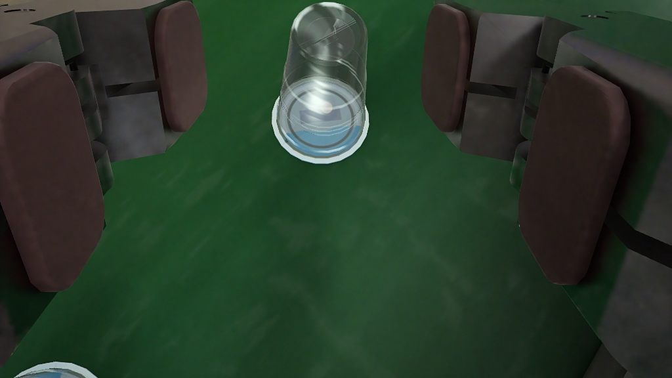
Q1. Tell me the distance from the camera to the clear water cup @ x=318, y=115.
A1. 25.4 cm

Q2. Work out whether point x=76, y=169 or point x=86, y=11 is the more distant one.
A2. point x=86, y=11

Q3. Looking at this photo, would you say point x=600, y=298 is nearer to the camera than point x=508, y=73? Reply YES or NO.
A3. YES

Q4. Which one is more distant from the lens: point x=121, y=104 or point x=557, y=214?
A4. point x=121, y=104

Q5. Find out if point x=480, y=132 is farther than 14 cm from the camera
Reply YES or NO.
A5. NO

